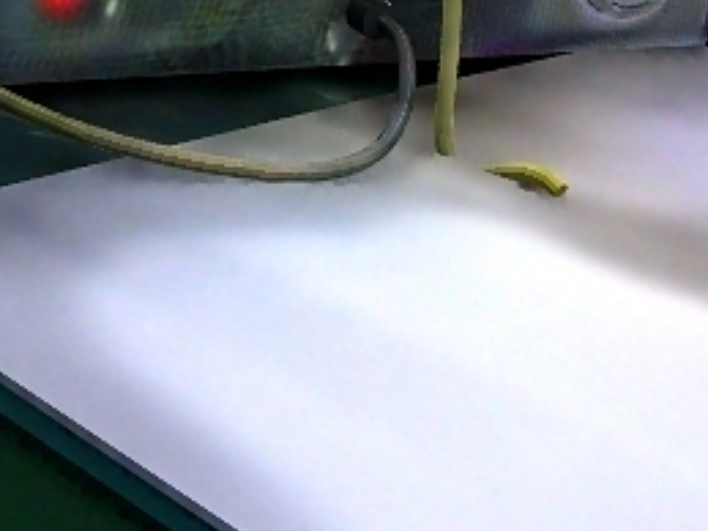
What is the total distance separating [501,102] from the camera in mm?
440

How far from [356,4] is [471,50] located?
0.142 ft

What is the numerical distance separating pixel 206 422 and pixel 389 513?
0.035 metres

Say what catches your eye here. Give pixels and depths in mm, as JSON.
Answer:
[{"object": "pale yellow hose", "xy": [99, 135], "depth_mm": 359}]

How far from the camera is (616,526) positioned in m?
0.260

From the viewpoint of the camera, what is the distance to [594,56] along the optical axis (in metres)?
0.491

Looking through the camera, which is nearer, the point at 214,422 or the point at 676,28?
the point at 214,422

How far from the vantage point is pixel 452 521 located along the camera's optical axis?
25.4cm

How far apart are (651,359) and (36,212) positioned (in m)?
0.120

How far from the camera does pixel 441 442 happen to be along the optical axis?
0.275 meters

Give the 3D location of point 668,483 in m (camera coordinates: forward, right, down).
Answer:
(0.274, 0.049, 0.034)

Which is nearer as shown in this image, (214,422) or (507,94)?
(214,422)

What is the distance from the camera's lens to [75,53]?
1.324 feet

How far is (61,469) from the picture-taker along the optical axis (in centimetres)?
26.1

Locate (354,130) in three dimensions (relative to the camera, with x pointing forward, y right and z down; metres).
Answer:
(0.406, 0.000, -0.032)

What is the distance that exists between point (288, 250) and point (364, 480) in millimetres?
84

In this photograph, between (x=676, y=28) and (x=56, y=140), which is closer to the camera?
(x=56, y=140)

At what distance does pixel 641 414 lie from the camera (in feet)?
0.966
